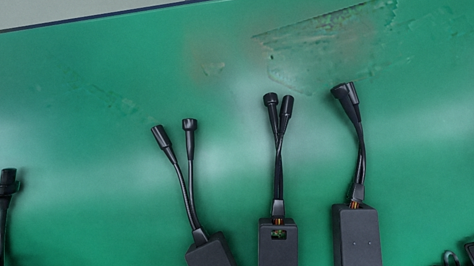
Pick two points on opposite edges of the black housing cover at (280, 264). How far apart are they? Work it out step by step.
Physical span ≈ 3.5 cm
Edges: (258, 264), (298, 264)
Span in the image = 298 − 258 = 40 px
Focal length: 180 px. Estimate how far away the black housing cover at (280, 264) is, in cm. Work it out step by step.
Distance = focal length × physical span / span in the image = 180 × 3.5 / 40 = 15.8 cm
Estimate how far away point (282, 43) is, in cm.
18.5
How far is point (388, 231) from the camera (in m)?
0.177
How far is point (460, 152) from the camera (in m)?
0.181
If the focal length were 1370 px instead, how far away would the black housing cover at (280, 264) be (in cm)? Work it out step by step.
Distance = focal length × physical span / span in the image = 1370 × 3.5 / 40 = 119.9 cm
